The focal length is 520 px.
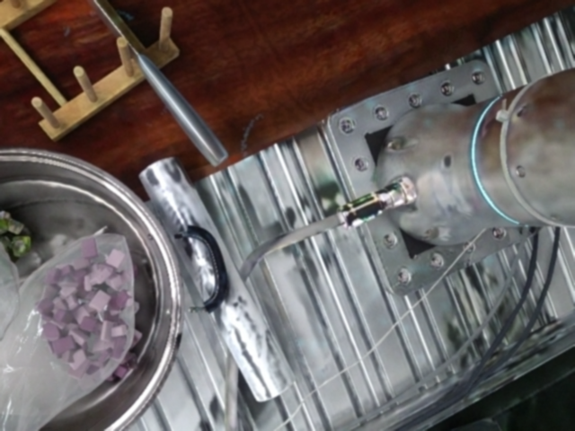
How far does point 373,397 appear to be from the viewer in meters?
0.595

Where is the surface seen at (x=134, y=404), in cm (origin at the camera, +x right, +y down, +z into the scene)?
(-13.6, 16.8, 45.9)

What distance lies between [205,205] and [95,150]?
124 millimetres

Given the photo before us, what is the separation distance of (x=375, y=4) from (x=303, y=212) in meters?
0.261

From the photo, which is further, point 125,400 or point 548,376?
point 548,376

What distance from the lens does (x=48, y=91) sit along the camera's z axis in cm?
50.5

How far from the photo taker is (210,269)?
1.618 feet

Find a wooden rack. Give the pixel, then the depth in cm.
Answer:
[71, 113], 50.6 cm

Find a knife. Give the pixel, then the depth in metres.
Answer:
(155, 77), 0.447 metres

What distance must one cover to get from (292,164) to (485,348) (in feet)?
1.073

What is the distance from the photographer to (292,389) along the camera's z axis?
0.570m

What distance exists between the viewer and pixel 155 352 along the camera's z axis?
50.3 cm

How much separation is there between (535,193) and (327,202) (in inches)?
9.66

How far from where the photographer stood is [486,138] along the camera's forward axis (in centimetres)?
42.2

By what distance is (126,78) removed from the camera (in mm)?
520

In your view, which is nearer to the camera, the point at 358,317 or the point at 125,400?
the point at 125,400

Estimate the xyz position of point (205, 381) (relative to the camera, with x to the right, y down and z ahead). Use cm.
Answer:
(-8.7, 17.6, 54.7)

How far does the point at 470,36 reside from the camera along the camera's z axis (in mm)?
636

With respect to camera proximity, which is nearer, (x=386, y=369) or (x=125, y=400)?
(x=125, y=400)
